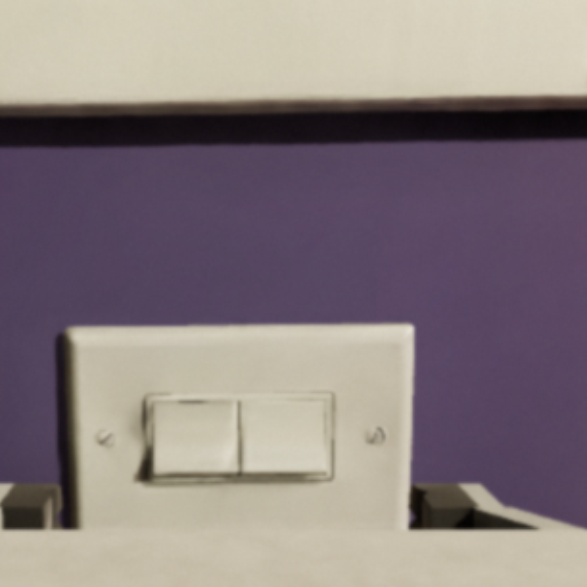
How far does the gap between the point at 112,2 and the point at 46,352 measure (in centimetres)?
12.3

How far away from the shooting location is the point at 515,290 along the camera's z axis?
0.28 meters

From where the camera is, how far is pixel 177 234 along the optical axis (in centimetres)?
26.2

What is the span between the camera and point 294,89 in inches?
9.44

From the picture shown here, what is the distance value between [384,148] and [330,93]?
0.03 meters

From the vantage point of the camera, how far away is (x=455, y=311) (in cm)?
27.7

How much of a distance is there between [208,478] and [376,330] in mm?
81

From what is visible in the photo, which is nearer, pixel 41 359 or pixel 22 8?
pixel 22 8

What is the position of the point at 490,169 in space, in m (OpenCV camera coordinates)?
(0.068, -0.043, 0.270)

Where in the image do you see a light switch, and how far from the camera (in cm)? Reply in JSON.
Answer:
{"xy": [98, 363], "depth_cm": 26.1}

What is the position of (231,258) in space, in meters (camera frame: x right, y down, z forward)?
(-0.022, -0.013, 0.266)

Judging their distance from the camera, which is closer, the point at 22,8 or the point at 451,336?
the point at 22,8

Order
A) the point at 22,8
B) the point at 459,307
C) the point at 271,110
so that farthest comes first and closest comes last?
the point at 459,307, the point at 271,110, the point at 22,8

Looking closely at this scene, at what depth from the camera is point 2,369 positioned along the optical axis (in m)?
0.26

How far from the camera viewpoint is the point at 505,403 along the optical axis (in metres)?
0.28

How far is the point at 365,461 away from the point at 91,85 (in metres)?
0.16

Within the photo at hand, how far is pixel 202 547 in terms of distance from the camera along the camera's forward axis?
10.7cm

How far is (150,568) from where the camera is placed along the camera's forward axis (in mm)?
100
